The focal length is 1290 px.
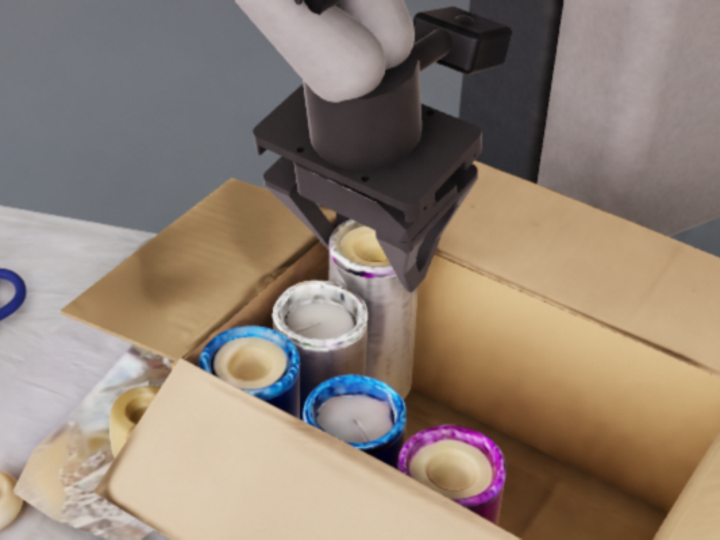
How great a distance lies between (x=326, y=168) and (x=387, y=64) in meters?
0.062

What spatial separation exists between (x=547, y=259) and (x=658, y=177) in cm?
17.5

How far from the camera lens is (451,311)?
2.454 feet

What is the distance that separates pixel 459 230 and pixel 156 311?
180 millimetres

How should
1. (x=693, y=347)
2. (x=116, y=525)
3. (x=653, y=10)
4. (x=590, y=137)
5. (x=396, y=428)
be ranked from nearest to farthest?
1. (x=396, y=428)
2. (x=693, y=347)
3. (x=116, y=525)
4. (x=653, y=10)
5. (x=590, y=137)

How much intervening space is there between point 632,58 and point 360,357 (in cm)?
26.4

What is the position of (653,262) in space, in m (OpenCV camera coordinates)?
(0.163, -0.004, 0.719)

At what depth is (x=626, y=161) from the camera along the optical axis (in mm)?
842

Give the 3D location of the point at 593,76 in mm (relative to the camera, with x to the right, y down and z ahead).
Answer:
(150, -125, 832)

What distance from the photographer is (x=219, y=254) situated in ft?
2.391

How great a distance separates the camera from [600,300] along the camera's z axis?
0.700 m

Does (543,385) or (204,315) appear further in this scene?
(543,385)

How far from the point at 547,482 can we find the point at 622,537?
0.054 m

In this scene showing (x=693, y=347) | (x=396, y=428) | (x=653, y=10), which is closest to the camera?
(x=396, y=428)

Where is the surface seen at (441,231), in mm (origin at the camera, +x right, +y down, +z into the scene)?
(43, -21, 693)

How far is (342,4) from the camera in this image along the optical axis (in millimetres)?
607

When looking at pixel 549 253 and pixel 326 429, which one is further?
pixel 549 253

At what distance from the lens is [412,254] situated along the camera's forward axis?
2.156ft

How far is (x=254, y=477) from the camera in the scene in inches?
24.24

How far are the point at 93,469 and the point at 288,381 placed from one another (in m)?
0.162

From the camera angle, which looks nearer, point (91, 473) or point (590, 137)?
point (91, 473)

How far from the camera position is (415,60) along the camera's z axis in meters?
0.620

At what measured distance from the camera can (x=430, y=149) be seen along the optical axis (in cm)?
64.3
